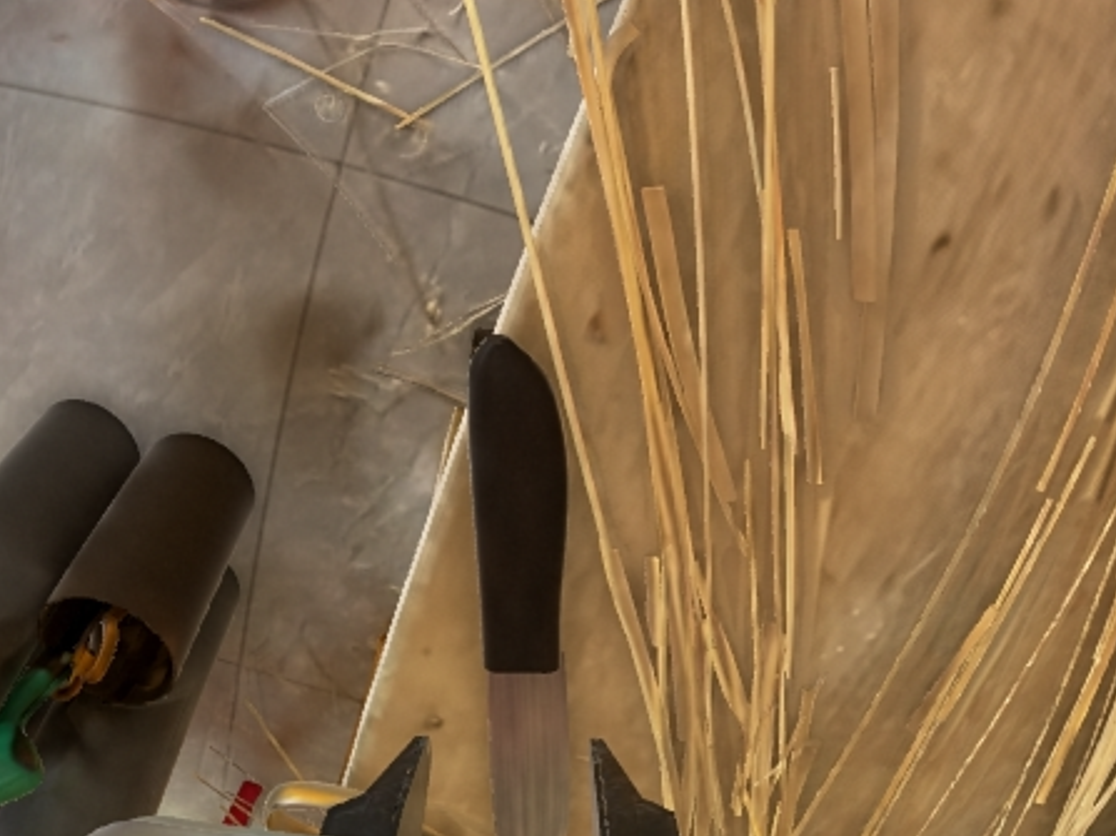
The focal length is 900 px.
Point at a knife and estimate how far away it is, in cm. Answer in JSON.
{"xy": [508, 480], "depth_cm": 20.7}
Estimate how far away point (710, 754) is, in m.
0.282
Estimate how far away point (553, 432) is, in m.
0.201
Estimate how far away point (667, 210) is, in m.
0.179
